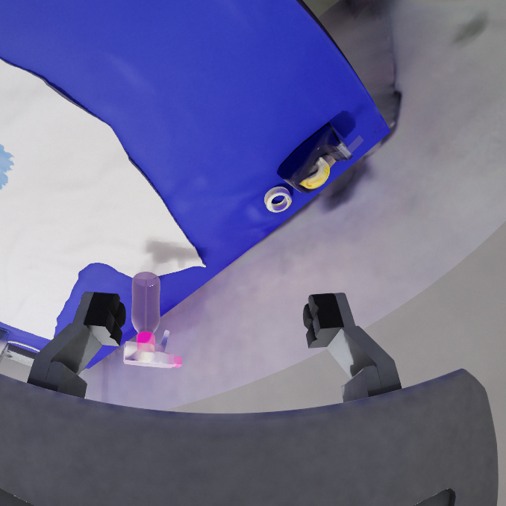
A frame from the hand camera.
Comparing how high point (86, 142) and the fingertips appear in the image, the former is higher.
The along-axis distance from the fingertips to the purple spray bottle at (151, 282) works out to 226 millimetres.
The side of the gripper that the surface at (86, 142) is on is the left.
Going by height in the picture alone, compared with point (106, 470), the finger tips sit higher.
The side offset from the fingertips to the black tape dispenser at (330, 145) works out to 140 millimetres right.
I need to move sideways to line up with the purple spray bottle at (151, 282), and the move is 127 millimetres left.
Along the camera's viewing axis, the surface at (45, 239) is 400 millimetres out.
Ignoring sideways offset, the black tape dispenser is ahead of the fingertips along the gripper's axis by 245 millimetres.
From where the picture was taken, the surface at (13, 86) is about 225 millimetres away.
